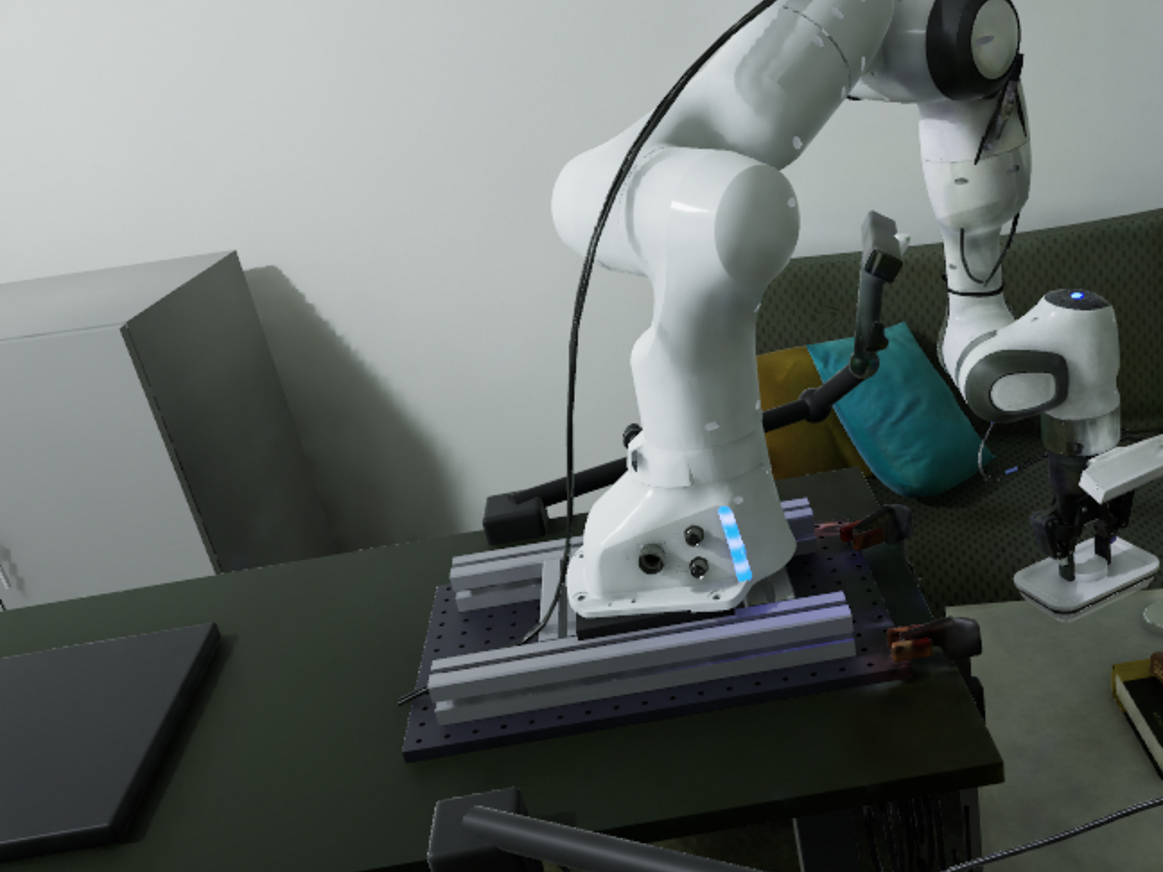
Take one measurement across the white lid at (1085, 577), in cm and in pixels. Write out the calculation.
Actual size ≈ 16.4 cm
Opposite edges: (1030, 603), (1146, 550)
Size in pixels = √((1146 - 1030)² + (603 - 550)²) = 128 px
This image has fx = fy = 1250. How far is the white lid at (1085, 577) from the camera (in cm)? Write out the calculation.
Distance from the camera = focal length · actual size / size in pixels = 1250 · 16.4 / 128 = 160.2 cm
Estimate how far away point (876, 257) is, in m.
1.43
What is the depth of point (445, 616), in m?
1.31
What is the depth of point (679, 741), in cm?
107.6
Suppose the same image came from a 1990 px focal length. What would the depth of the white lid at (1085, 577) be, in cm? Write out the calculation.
Distance from the camera = focal length · actual size / size in pixels = 1990 · 16.4 / 128 = 255.0 cm
